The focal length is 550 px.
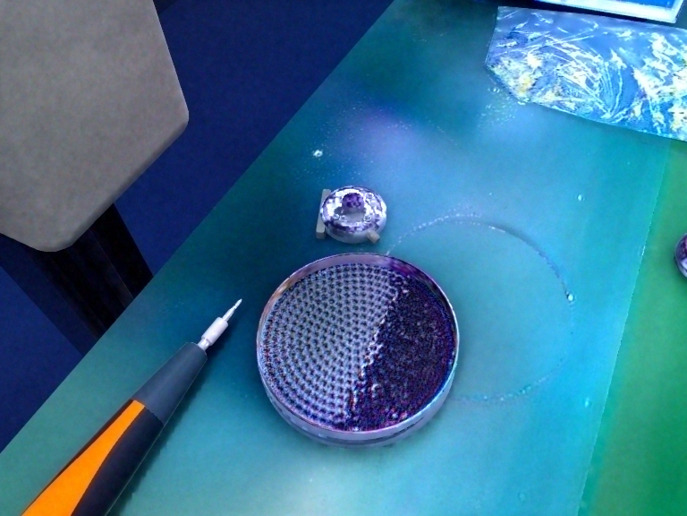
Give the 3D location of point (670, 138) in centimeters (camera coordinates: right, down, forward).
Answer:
(27.9, -10.2, 46.9)

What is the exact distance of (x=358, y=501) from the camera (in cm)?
31.2

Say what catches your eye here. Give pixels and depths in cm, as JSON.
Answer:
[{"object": "crumpled plastic bag", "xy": [640, 90], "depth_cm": 49.6}, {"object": "round dish", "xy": [383, 317], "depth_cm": 36.8}]

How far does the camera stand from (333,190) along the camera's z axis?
45.8 centimetres

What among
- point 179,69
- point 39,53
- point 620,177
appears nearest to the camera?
point 39,53

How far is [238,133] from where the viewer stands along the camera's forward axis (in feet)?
5.409

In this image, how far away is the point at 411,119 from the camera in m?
0.508

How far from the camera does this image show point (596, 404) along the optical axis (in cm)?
34.0

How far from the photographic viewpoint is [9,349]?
4.048ft

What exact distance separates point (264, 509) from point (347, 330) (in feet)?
0.387

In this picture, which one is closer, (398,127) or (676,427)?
(676,427)

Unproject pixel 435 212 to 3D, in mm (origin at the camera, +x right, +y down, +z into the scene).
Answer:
(73, -36, 439)

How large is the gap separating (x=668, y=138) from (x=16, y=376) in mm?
1276

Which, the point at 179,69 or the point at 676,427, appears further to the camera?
the point at 179,69

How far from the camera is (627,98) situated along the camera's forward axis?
49.5cm

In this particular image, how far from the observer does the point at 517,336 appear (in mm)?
370

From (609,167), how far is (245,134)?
4.335 ft

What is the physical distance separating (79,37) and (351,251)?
0.742ft
